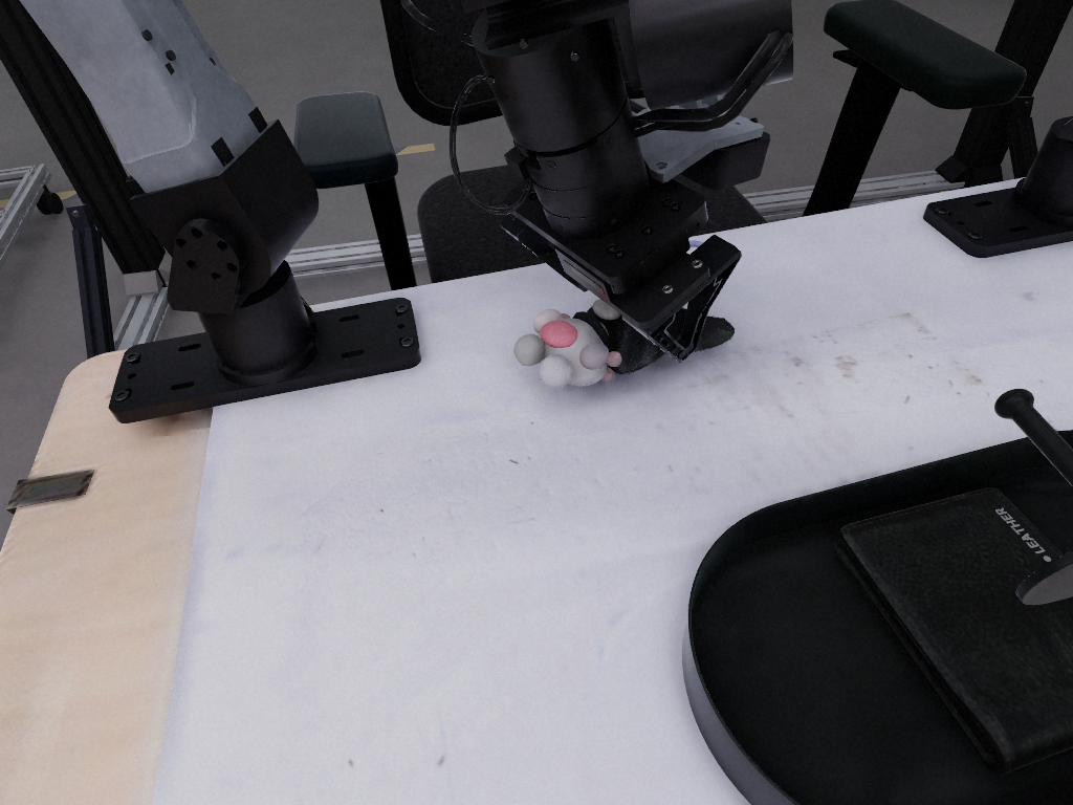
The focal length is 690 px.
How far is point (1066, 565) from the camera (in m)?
0.13
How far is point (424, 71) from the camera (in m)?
0.98
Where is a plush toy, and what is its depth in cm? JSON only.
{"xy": [608, 339], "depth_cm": 41.7}
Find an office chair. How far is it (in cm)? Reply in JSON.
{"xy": [938, 77], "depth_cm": 62.6}
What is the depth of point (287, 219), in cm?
38.1
